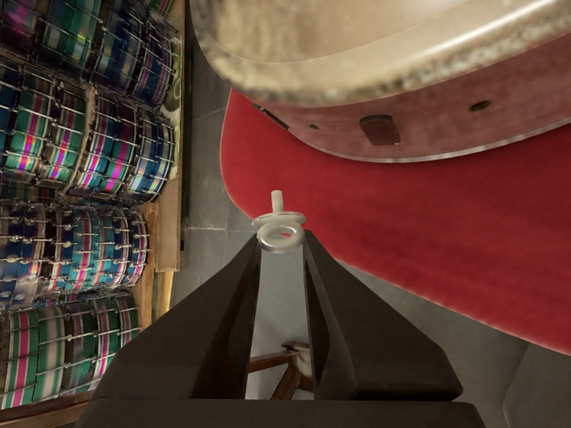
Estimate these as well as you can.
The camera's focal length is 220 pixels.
camera-to-small off-white ring peg seen at (x=278, y=226) distance: 107 mm
estimated 3D distance, the small off-white ring peg seen at (x=278, y=226) to point (x=434, y=122): 90 mm
point (x=227, y=293) depth from viewpoint: 65 mm
more distant: point (x=77, y=72) or point (x=434, y=122): Point (x=77, y=72)
